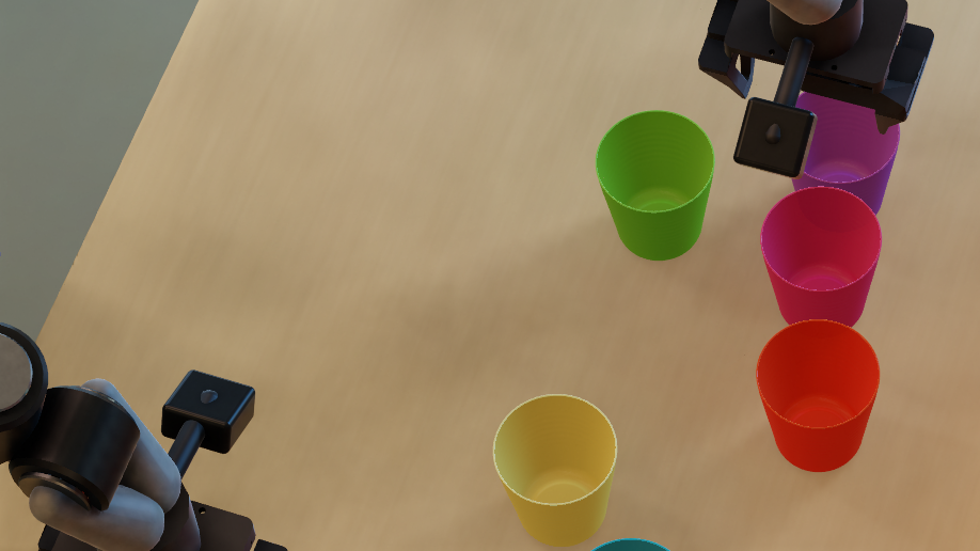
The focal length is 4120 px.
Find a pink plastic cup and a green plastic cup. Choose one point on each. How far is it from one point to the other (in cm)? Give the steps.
Pink plastic cup: pixel (810, 263), depth ~ 269.5 cm
Green plastic cup: pixel (679, 170), depth ~ 271.3 cm
Gap across the image ~ 10.5 cm
Depth gap = 271.3 - 269.5 = 1.8 cm
Distance = sqrt(gap across the image**2 + depth gap**2) = sqrt(10.5**2 + 1.8**2) = 10.7 cm
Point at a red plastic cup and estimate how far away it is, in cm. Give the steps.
Pixel: (817, 421)
Edges: (800, 321), (847, 462)
Apparent size = sqrt((847 - 800)**2 + (462 - 321)**2) = 149 px
Real size ~ 9.8 cm
Depth = focal length * real size / apparent size = 4120 * 9.8 / 149 = 271.0 cm
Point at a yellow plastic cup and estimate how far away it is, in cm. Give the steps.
Pixel: (548, 436)
Edges: (555, 394), (555, 546)
Apparent size = 546 - 394 = 152 px
Real size ~ 9.9 cm
Depth = focal length * real size / apparent size = 4120 * 9.9 / 152 = 268.3 cm
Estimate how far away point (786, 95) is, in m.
2.503
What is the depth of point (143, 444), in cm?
223.2
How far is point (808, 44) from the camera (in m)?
2.514
